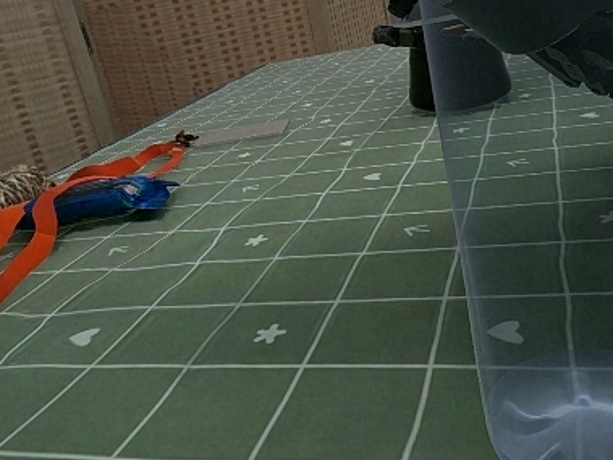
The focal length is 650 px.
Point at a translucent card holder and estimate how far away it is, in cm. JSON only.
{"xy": [257, 128], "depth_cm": 65.8}
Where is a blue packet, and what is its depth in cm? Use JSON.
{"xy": [144, 193], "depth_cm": 47.2}
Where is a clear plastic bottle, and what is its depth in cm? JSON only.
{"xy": [579, 96], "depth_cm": 12.3}
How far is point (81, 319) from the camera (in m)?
0.32
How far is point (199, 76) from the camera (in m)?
1.35
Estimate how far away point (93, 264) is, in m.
0.39
